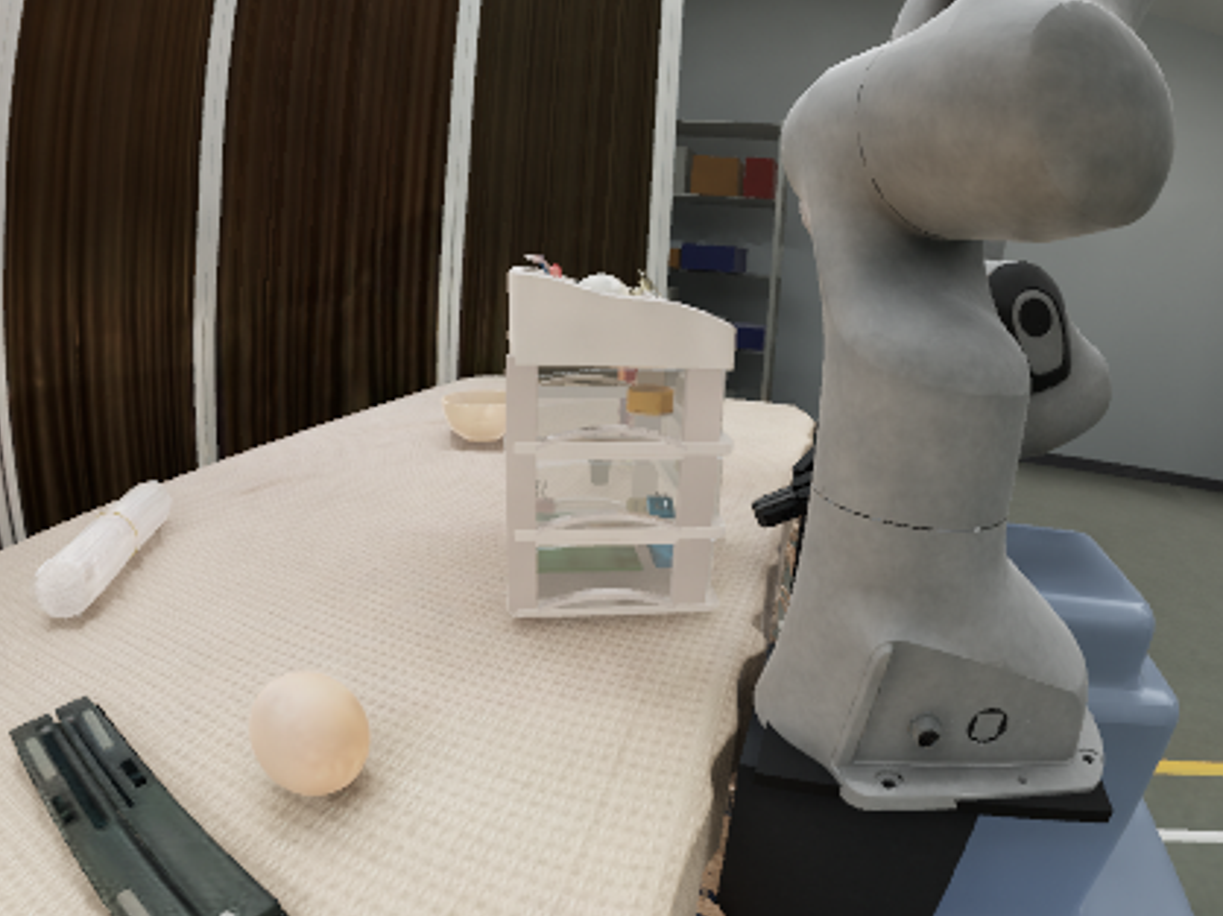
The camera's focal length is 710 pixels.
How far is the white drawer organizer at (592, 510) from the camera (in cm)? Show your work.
True size ≈ 15.6 cm
Opposite edges: (503, 441), (734, 441)
Size in the image = 734 − 503 = 231 px
Distance = focal length × true size ÷ size in the image = 710 × 15.6 ÷ 231 = 47.9 cm
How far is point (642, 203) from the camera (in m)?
1.68
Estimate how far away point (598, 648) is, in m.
0.47
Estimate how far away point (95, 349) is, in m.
0.93
